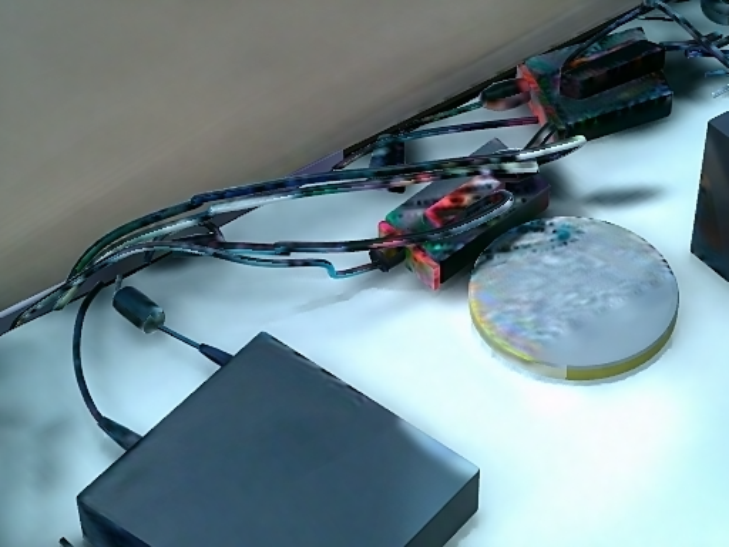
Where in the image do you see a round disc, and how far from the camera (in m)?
[581, 277], 1.126 m

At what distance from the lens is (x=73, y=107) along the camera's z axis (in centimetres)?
126.2

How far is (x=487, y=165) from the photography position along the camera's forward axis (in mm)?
1132

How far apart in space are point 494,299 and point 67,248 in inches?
9.68

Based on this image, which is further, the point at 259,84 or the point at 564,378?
the point at 259,84

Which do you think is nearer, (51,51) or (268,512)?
(268,512)

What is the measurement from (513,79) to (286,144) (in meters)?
0.141

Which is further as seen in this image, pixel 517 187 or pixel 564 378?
pixel 517 187

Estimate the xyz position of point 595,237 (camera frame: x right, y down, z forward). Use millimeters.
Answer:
(128, -20, 1148)

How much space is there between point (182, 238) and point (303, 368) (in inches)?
5.43

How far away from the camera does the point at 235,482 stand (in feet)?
3.301

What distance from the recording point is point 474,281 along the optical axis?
1.126 m

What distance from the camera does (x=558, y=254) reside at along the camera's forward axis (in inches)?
44.83

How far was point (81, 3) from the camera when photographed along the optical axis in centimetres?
133.0

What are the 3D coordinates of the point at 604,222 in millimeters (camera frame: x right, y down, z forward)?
(134, -28, 1156)

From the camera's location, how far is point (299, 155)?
1.219 metres

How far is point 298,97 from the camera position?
49.83 inches

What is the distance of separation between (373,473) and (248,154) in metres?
0.284
